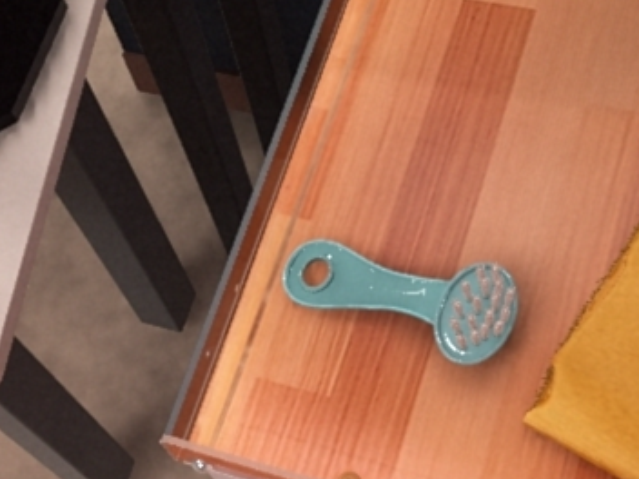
The distance of the spot at (x=195, y=109) from the teal brush at (x=463, y=312) is about 36.9 centimeters.
A string stretched from the spot at (x=80, y=173) to the spot at (x=39, y=298) would measure 31.4 centimeters.
The spot at (x=616, y=392) and the spot at (x=29, y=305) sit about 67.6 centimeters from each other.
The range from the camera to the spot at (x=605, y=409) is 43.3 centimeters.
